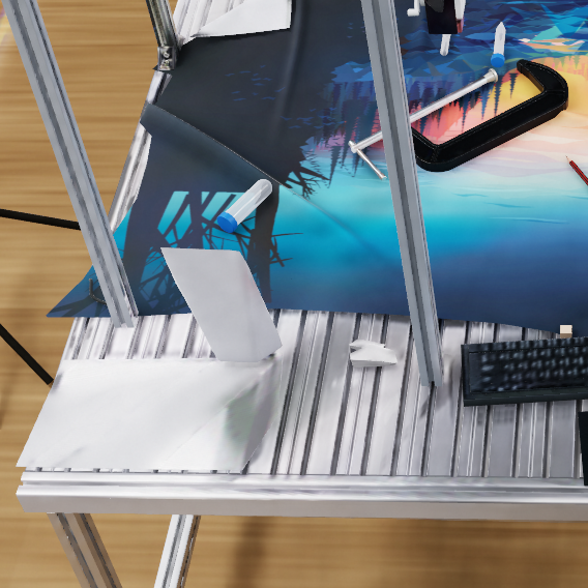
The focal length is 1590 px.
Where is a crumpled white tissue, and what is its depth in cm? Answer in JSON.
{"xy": [365, 355], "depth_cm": 221.1}
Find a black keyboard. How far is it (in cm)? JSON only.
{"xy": [578, 371], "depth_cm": 215.6}
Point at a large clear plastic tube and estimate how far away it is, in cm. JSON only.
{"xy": [241, 205], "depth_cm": 241.8}
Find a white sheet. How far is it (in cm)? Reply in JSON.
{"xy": [178, 414], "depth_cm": 218.1}
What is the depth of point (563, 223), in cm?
238.0
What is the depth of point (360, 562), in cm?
290.3
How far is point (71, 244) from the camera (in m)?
3.525
